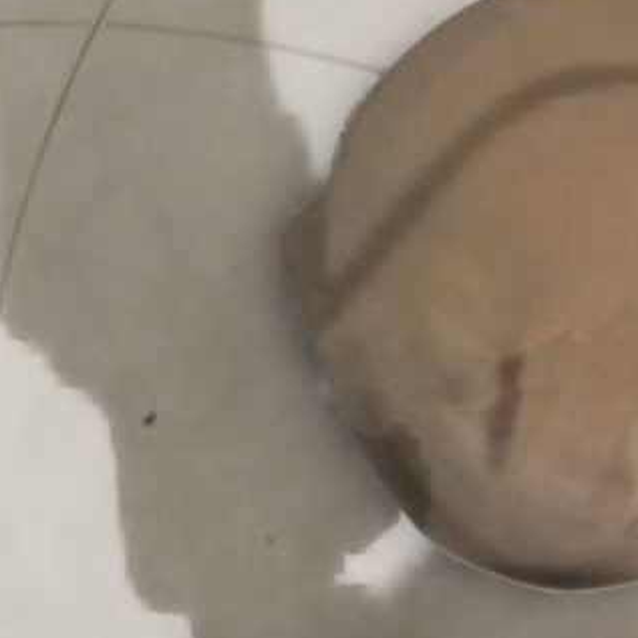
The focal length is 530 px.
So how far away from us is the surface at (216, 403) in this picture? Use inches. Answer in a sentence.
=> Along the camera's viewing axis, the surface at (216, 403) is 6.6 inches out.
Let me know the depth of the surface at (176, 99). Use inches. Answer in a sentence.
=> The surface at (176, 99) has a depth from the camera of 6.8 inches.
what's the real distance the surface at (349, 302) to the surface at (335, 196)
Use inches. Answer in a sentence.
=> The vector from the surface at (349, 302) to the surface at (335, 196) has a length of 1.2 inches.
Is the surface at (228, 246) further away from the camera than the surface at (447, 137)? Write 1 for yes and 0 for no.
=> 1
what's the real distance the surface at (176, 99) to the surface at (447, 137)
Use inches. Answer in a sentence.
=> The segment joining the surface at (176, 99) and the surface at (447, 137) has a length of 3.7 inches.
